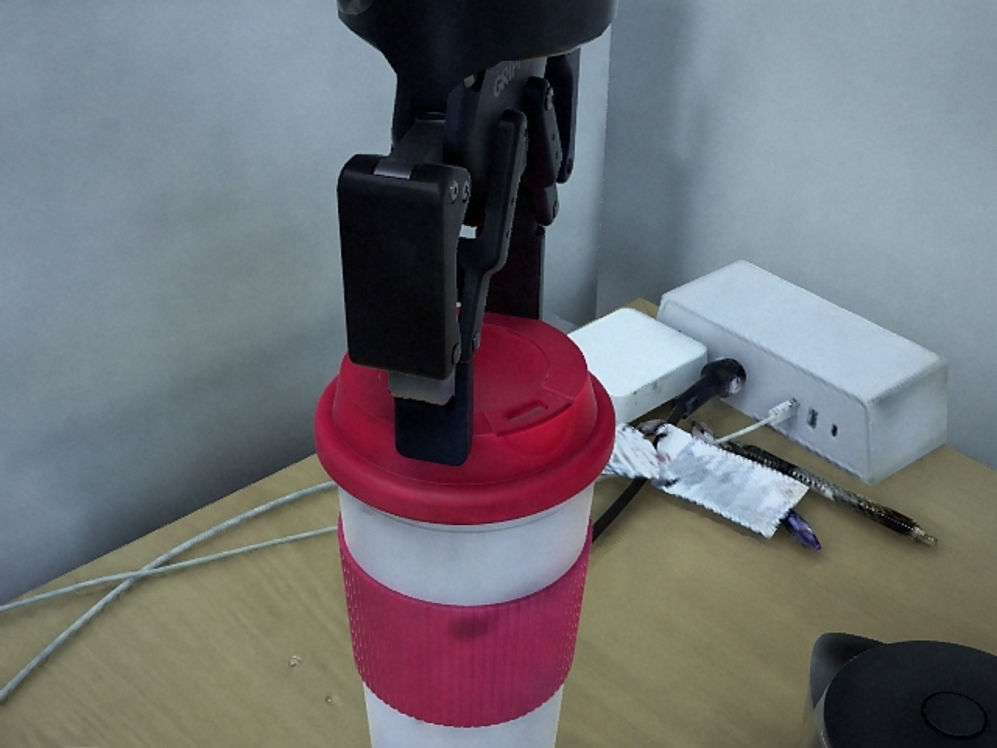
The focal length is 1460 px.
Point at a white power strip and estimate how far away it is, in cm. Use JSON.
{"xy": [831, 370], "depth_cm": 87.6}
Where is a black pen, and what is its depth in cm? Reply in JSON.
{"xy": [857, 501], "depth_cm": 84.4}
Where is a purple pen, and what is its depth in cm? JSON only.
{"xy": [804, 532], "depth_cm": 81.7}
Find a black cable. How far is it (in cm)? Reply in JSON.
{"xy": [608, 521], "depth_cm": 82.5}
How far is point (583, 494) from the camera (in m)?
0.455
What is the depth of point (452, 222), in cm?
35.5
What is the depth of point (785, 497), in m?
0.835
